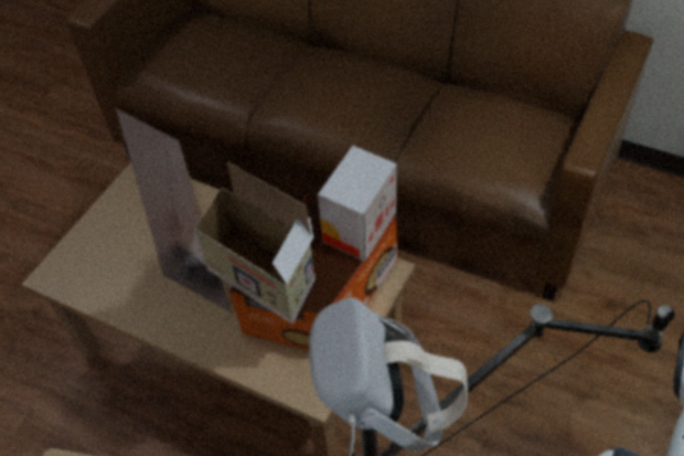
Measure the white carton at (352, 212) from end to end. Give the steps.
Real span ≈ 28.0 cm
Edges: (336, 248), (379, 155)
Span in the image = √((379 - 336)² + (248 - 155)²) = 102 px
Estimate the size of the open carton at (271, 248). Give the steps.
Real span ≈ 32.2 cm
Edges: (205, 212), (313, 272)
Span in the image = √((313 - 205)² + (272 - 212)²) = 124 px
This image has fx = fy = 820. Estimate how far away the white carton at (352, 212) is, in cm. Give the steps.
Distance = focal length · real span / span in the image = 820 · 28.0 / 102 = 225.1 cm
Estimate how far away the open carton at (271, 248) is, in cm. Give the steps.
Distance = focal length · real span / span in the image = 820 · 32.2 / 124 = 212.9 cm
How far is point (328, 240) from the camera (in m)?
2.263
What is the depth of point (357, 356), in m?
1.113
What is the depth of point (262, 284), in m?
2.070
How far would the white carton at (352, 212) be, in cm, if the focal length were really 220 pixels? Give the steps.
Distance = focal length · real span / span in the image = 220 · 28.0 / 102 = 60.4 cm
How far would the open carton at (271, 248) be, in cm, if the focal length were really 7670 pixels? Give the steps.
Distance = focal length · real span / span in the image = 7670 · 32.2 / 124 = 1991.7 cm
